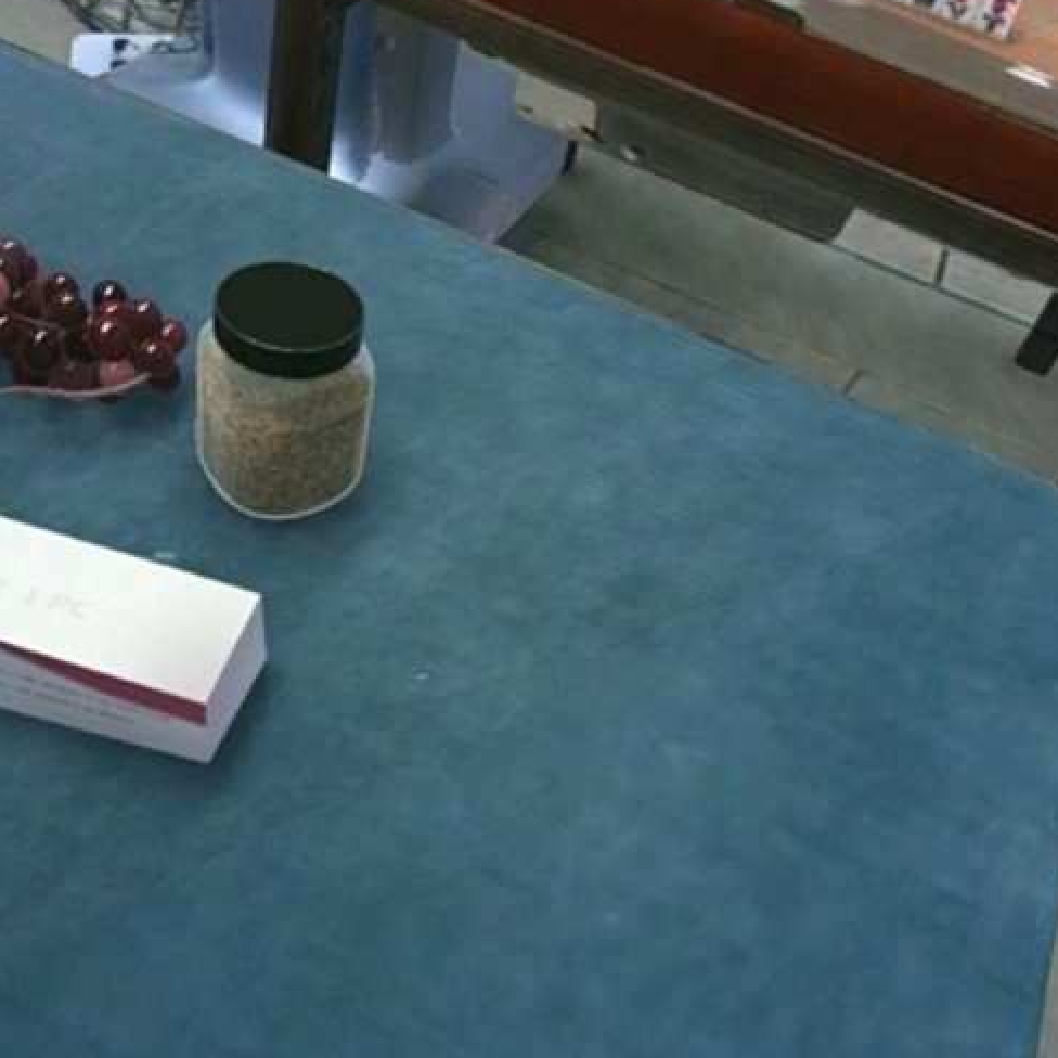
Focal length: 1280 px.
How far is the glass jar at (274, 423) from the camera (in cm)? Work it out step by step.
Physical size: about 7.7 cm
Endpoints: (197, 412), (365, 436)
Size in pixels = sqrt((365 - 197)^2 + (436 - 412)^2) = 170 px
Distance = focal length * physical size / size in pixels = 1280 * 7.7 / 170 = 58.0 cm
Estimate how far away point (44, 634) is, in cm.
48.3
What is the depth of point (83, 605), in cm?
49.5
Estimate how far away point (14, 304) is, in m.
0.635
